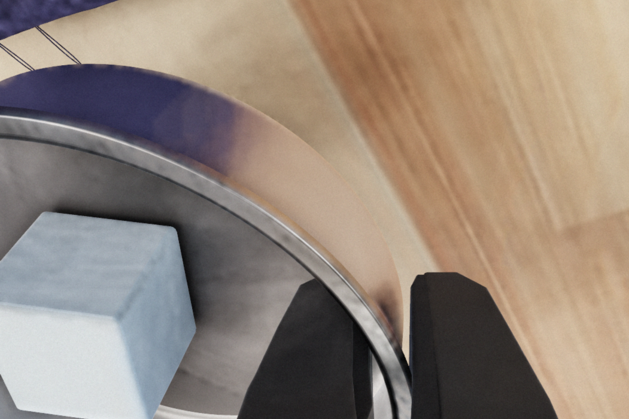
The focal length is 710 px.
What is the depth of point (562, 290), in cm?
17.1
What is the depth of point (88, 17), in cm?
14.1
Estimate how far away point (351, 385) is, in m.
0.088
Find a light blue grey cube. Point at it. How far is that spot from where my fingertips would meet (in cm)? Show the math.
Where the fingertips would meet: pixel (390, 320), depth ≈ 12.0 cm
Light blue grey cube: pixel (72, 357), depth ≈ 10.6 cm
Forward = object depth - fingertip depth = 10.6 - 12.0 = -1.4 cm
Right of the fingertips ≈ -4.8 cm
Down from the fingertips ≈ 0.4 cm
Distance = √(forward² + right² + down²) = √((-1.4)² + (-4.8)² + 0.4²) = 5.0 cm
